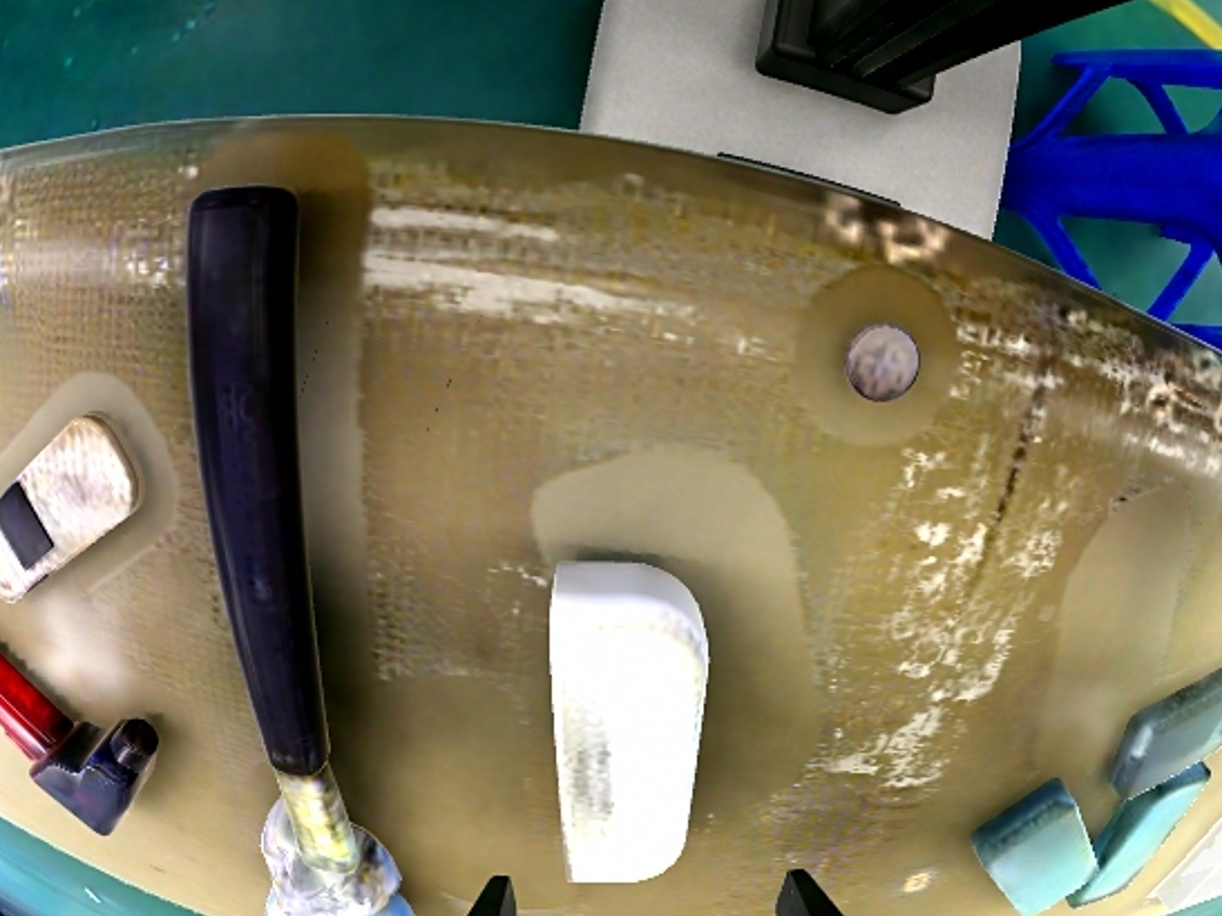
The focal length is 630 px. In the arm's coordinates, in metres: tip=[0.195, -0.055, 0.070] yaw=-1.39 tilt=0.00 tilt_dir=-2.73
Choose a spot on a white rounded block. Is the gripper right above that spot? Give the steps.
White rounded block: at (622, 617)
Where the gripper would land: (643, 782)
Offset right in the image ≈ -0.006 m
Offset up in the image ≈ 0.042 m
Image right, in the arm's axes = (cos(yaw), sin(yaw)) = (cos(-1.39), sin(-1.39)) = (0.180, -0.984)
Image up, in the arm's axes = (-sin(yaw), cos(yaw)) = (0.984, 0.180)
Move = offset right · image right + offset up · image up = -0.006 · (0.180, -0.984) + 0.042 · (0.984, 0.180) = (0.040, 0.013) m
New position = tip + move = (0.195, -0.055) + (0.040, 0.013) = (0.235, -0.042) m
Distance to move = √(0.040² + 0.013²) = 0.042 m
Lined up (within 0.02 m)? 0.042 ≥ 0.02, so no
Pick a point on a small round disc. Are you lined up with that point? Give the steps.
Small round disc: at (872, 369)
Where the gripper would land: (643, 782)
Offset right in the image ≈ 0.044 m
Offset up in the image ≈ 0.083 m
Image right, in the arm's axes = (cos(yaw), sin(yaw)) = (cos(-1.39), sin(-1.39)) = (0.180, -0.984)
Image up, in the arm's axes = (-sin(yaw), cos(yaw)) = (0.984, 0.180)
Move = offset right · image right + offset up · image up = 0.044 · (0.180, -0.984) + 0.083 · (0.984, 0.180) = (0.090, -0.028) m
New position = tip + move = (0.195, -0.055) + (0.090, -0.028) = (0.285, -0.083) m
Distance to move = √(0.090² + (-0.028)²) = 0.094 m
Lined up (within 0.02 m)? 0.094 ≥ 0.02, so no
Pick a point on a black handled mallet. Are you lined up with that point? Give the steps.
Black handled mallet: at (258, 269)
Where the gripper would land: (643, 782)
Offset right in the image ≈ -0.068 m
Offset up in the image ≈ 0.105 m
Image right, in the arm's axes = (cos(yaw), sin(yaw)) = (cos(-1.39), sin(-1.39)) = (0.180, -0.984)
Image up, in the arm's axes = (-sin(yaw), cos(yaw)) = (0.984, 0.180)
Move = offset right · image right + offset up · image up = -0.068 · (0.180, -0.984) + 0.105 · (0.984, 0.180) = (0.091, 0.086) m
New position = tip + move = (0.195, -0.055) + (0.091, 0.086) = (0.286, 0.031) m
Distance to move = √(0.091² + 0.086²) = 0.125 m
Lined up (within 0.02 m)? 0.125 ≥ 0.02, so no
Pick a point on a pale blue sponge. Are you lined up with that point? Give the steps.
Pale blue sponge: at (1035, 879)
Where the gripper would land: (643, 782)
Offset right in the image ≈ 0.158 m
Offset up in the image ≈ -0.098 m
Image right, in the arm's axes = (cos(yaw), sin(yaw)) = (cos(-1.39), sin(-1.39)) = (0.180, -0.984)
Image up, in the arm's axes = (-sin(yaw), cos(yaw)) = (0.984, 0.180)
Move = offset right · image right + offset up · image up = 0.158 · (0.180, -0.984) + (-0.098) · (0.984, 0.180) = (-0.068, -0.173) m
New position = tip + move = (0.195, -0.055) + (-0.068, -0.173) = (0.127, -0.228) m
Distance to move = √((-0.068)² + (-0.173)²) = 0.186 m
Lined up (within 0.02 m)? 0.186 ≥ 0.02, so no
